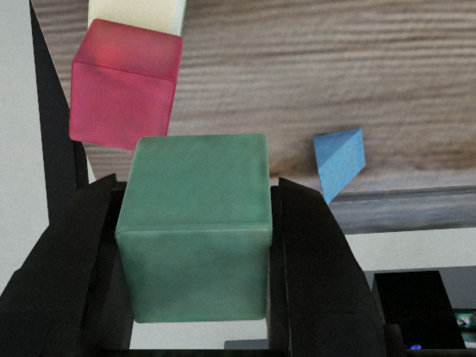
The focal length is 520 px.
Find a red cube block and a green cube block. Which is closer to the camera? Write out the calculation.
Red cube block: at (111, 72), depth ≈ 14.7 cm
Green cube block: at (183, 259), depth ≈ 10.0 cm
Comparison: 10.0 < 14.7
Answer: green cube block
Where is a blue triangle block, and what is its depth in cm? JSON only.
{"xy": [332, 168], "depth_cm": 29.4}
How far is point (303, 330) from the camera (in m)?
0.08
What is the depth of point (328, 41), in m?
0.27
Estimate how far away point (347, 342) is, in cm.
8.0
